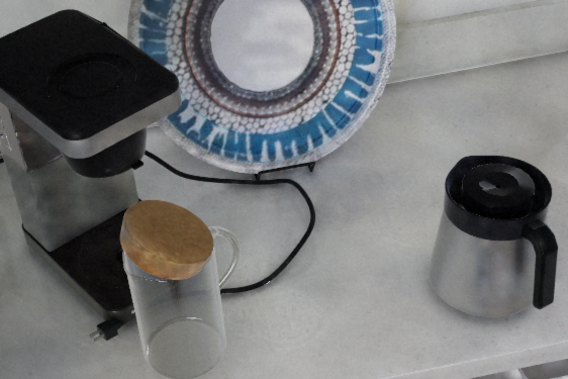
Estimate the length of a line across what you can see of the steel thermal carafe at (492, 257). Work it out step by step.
True span ≈ 21.5 cm
Edges: (488, 317), (501, 155)
Span in pixels = √((501 - 488)² + (317 - 155)²) = 163 px
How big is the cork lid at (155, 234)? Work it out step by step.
True span ≈ 11.1 cm
Edges: (123, 218), (207, 260)
Span in pixels = √((207 - 123)² + (260 - 218)²) = 94 px
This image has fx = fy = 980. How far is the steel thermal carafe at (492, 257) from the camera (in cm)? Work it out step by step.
Depth = focal length · true span / span in pixels = 980 · 21.5 / 163 = 129.3 cm
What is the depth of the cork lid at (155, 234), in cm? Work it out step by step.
Depth = focal length · true span / span in pixels = 980 · 11.1 / 94 = 115.7 cm
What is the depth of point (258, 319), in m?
1.358
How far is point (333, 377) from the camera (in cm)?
127.3
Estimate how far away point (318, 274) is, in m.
1.411
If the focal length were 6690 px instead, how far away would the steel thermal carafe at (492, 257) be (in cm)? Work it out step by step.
Depth = focal length · true span / span in pixels = 6690 · 21.5 / 163 = 882.4 cm
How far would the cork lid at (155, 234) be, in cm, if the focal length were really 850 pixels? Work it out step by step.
Depth = focal length · true span / span in pixels = 850 · 11.1 / 94 = 100.4 cm
